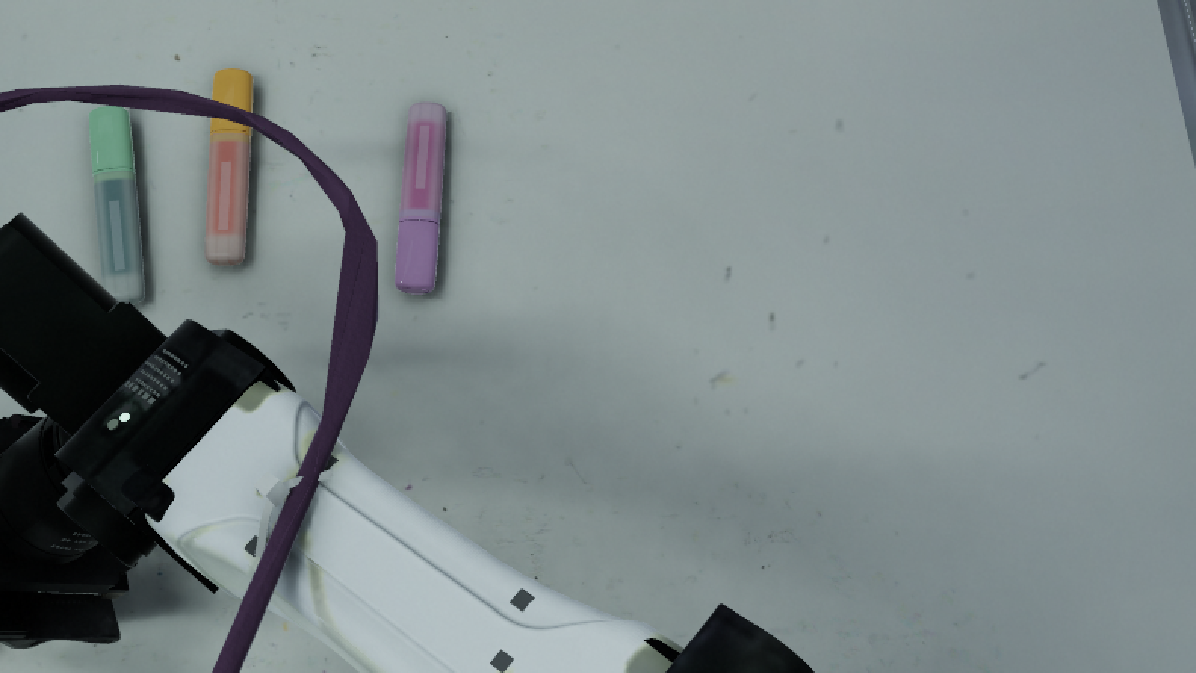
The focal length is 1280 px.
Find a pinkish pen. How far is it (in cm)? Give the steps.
Pixel: (227, 158)
Edge pixels: (224, 266), (230, 130)
Span in the image = √((230 − 224)² + (266 − 130)²) = 136 px
Real span ≈ 8.2 cm
Distance from the camera = focal length × real span / span in the image = 1280 × 8.2 / 136 = 77.2 cm
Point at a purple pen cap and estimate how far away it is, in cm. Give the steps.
Pixel: (415, 274)
Edge pixels: (414, 294), (419, 221)
Span in the image = √((419 − 414)² + (294 − 221)²) = 73 px
Real span ≈ 4.3 cm
Distance from the camera = focal length × real span / span in the image = 1280 × 4.3 / 73 = 75.4 cm
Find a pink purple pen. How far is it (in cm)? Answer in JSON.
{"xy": [418, 176], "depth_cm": 74.0}
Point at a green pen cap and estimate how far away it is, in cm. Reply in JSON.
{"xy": [109, 118], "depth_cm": 74.2}
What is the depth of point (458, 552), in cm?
35.7
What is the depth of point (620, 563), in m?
0.69
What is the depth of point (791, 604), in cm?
69.0
